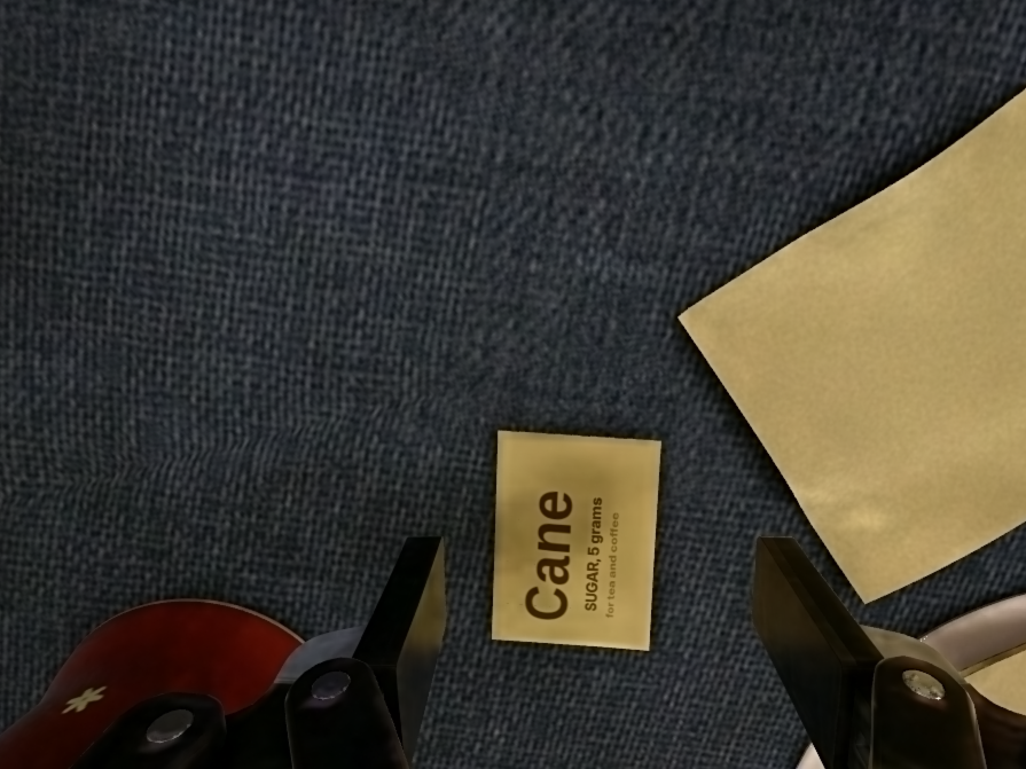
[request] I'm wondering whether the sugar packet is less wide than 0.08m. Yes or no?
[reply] Yes.
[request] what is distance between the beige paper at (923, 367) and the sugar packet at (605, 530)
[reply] Just about 0.099m.
